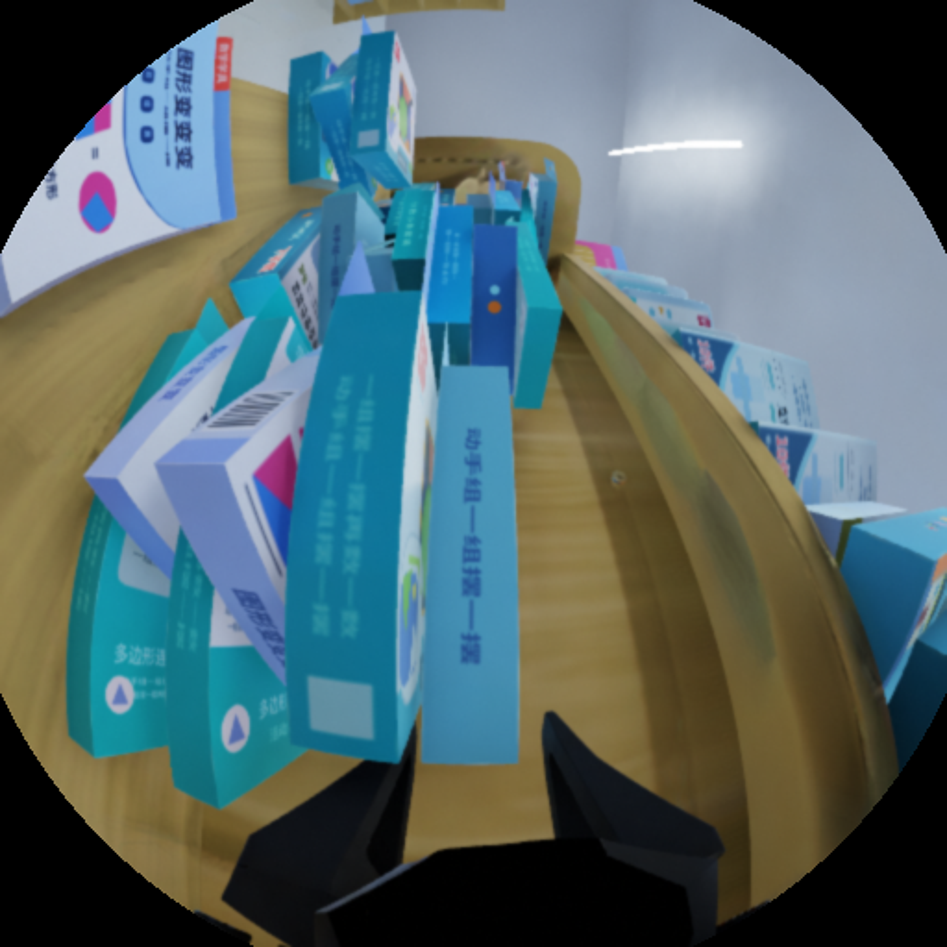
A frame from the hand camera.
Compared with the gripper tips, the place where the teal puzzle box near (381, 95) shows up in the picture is higher.
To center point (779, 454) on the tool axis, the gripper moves 19.6 centimetres right and 8.6 centimetres up.
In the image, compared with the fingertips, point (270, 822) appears lower.
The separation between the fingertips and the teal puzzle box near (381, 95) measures 35.6 centimetres.
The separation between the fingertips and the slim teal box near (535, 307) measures 19.1 centimetres.
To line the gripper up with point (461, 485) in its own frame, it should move 0.6 centimetres left and 8.2 centimetres up.
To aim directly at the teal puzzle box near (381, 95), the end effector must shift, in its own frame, up.
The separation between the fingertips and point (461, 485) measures 8.4 centimetres.
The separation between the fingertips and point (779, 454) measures 23.1 centimetres.
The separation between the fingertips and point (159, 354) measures 19.6 centimetres.
